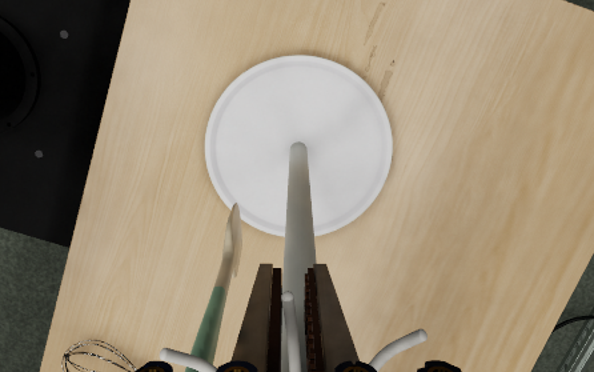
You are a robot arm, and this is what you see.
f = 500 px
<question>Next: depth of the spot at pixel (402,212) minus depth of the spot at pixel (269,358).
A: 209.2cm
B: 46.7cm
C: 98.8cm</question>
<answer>B</answer>
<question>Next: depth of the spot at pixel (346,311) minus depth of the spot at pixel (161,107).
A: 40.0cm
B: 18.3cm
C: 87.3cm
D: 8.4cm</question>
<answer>D</answer>
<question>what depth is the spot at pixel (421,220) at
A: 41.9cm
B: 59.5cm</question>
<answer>B</answer>
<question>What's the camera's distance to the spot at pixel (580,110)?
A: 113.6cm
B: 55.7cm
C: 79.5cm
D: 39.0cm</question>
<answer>B</answer>
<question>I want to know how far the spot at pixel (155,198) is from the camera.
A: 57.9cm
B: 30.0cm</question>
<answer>A</answer>
